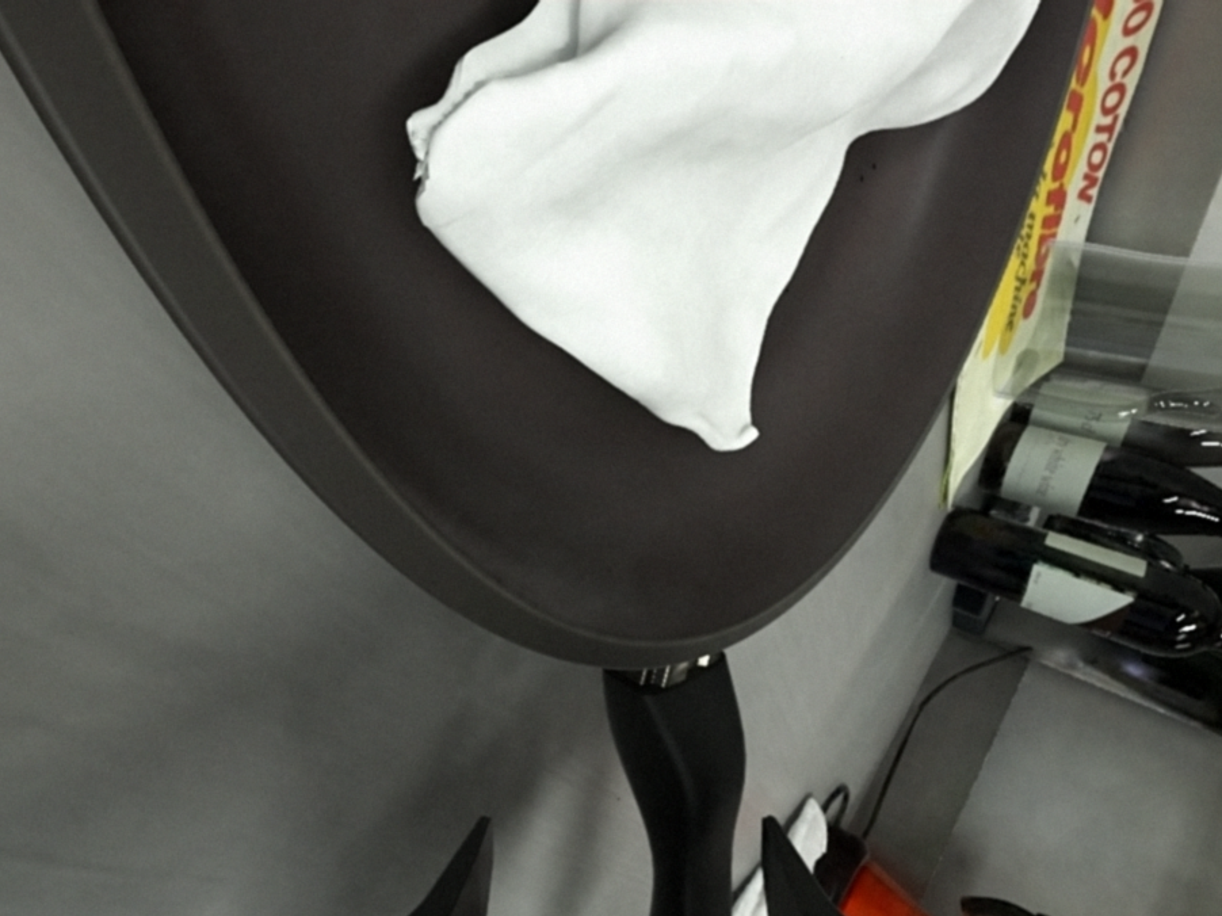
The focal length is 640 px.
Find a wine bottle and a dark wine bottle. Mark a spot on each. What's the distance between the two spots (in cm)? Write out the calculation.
Wine bottle: at (1127, 474), depth ≈ 60.8 cm
Dark wine bottle: at (995, 552), depth ≈ 59.3 cm
Offset across the image ≈ 15.2 cm
Depth offset = 60.8 - 59.3 = 1.5 cm
Straight-line distance = √(offset across the image² + depth offset²) = √(15.2² + 1.5²) = 15.3 cm
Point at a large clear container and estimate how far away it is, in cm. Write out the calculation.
Position in the image: (1172, 366)
Edges: (1155, 422), (1177, 257)
Size in pixels = √((1177 - 1155)² + (422 - 257)²) = 166 px
Physical size ≈ 12.0 cm
Distance from the camera = focal length · physical size / size in pixels = 640 · 12.0 / 166 = 46.3 cm
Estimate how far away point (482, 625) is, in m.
0.095
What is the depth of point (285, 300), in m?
0.098
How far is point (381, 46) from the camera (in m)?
0.108
